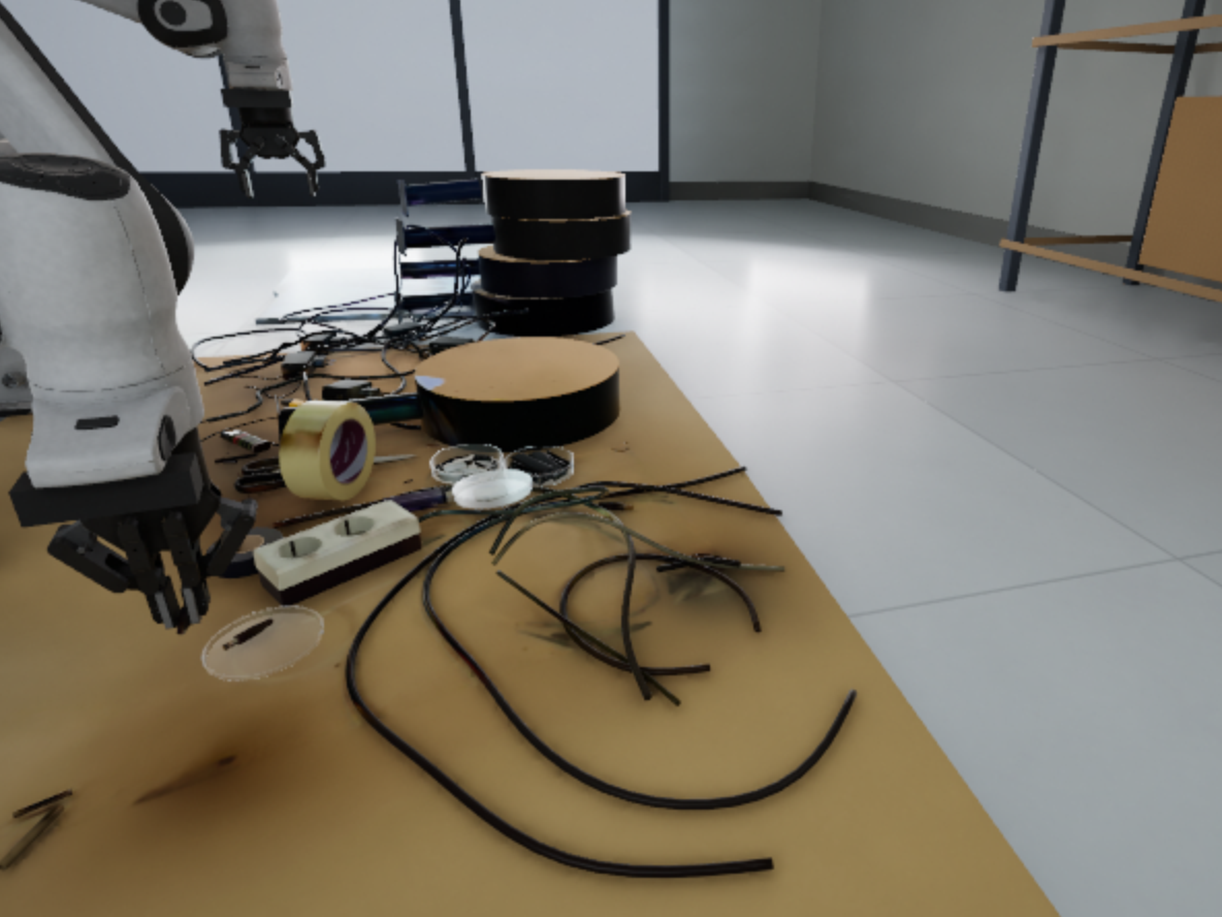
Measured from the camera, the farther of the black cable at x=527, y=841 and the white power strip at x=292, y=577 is the white power strip.
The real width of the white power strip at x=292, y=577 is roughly 7 centimeters.
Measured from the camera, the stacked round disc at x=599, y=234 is 153 centimeters away.
